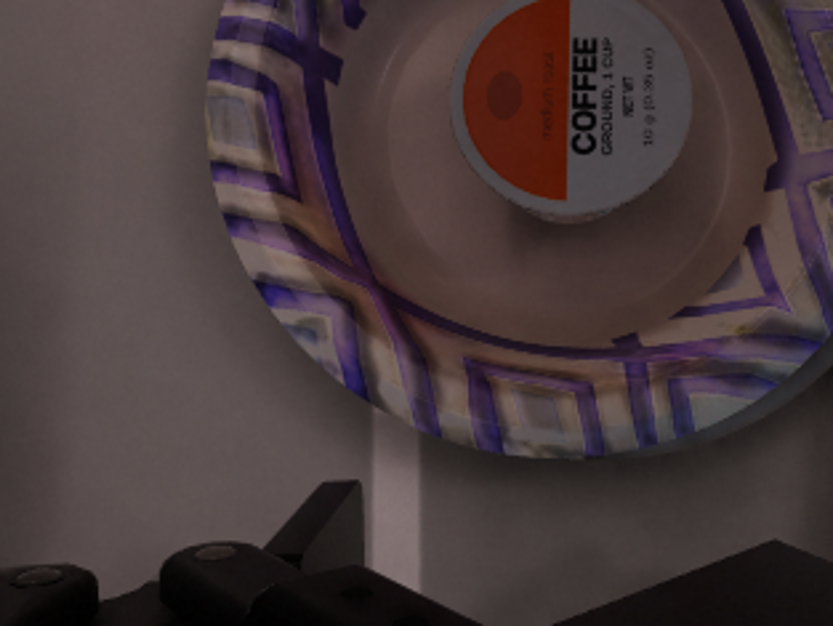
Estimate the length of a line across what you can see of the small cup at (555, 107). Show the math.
Physical span ≈ 5.0 cm
Opposite edges: (462, 154), (679, 45)
Span in the image = √((679 − 462)² + (154 − 45)²) = 243 px
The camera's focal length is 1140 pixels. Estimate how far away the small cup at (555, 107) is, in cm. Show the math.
Depth = focal length × physical span ÷ span in the image = 1140 × 5.0 ÷ 243 = 23.5 cm
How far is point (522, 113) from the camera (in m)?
0.23
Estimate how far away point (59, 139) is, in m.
0.28
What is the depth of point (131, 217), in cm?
27.4
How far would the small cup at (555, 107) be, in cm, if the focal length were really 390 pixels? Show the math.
Depth = focal length × physical span ÷ span in the image = 390 × 5.0 ÷ 243 = 8.0 cm
